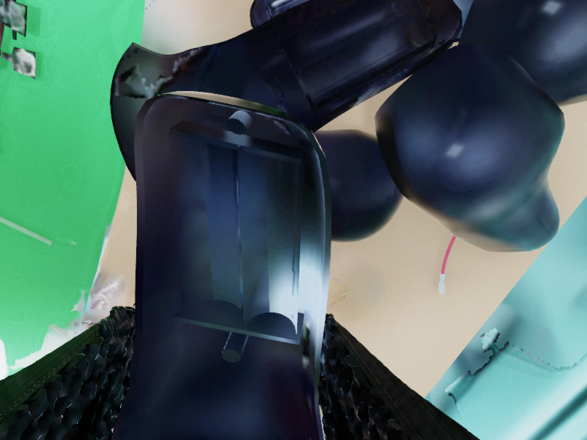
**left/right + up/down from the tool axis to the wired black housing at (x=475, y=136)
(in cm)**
right by 9 cm and up by 5 cm

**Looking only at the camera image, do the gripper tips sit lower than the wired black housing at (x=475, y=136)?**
yes

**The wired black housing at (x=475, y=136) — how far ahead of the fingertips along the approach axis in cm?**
5 cm

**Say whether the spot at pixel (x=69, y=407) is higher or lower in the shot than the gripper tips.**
lower

